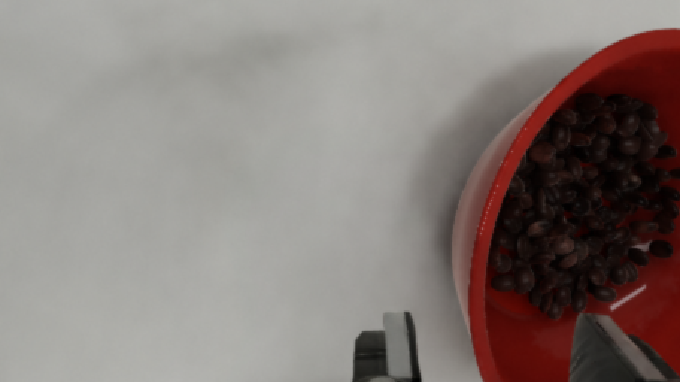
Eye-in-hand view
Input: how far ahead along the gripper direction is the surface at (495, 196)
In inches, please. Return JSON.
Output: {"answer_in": 1.8}
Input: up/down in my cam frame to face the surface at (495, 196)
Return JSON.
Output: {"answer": "up"}
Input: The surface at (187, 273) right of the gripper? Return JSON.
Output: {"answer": false}
